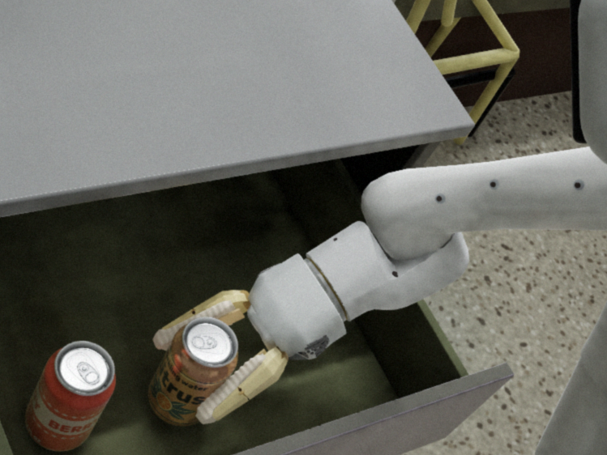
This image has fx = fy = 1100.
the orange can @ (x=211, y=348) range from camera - 1021 mm
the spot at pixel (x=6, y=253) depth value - 1149 mm
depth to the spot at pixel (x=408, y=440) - 1185 mm
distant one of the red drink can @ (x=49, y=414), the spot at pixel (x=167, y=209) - The spot at pixel (x=167, y=209)
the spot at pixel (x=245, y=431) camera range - 1137 mm
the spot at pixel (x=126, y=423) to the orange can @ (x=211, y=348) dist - 140 mm
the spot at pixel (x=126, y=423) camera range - 1088 mm
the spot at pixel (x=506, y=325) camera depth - 2233 mm
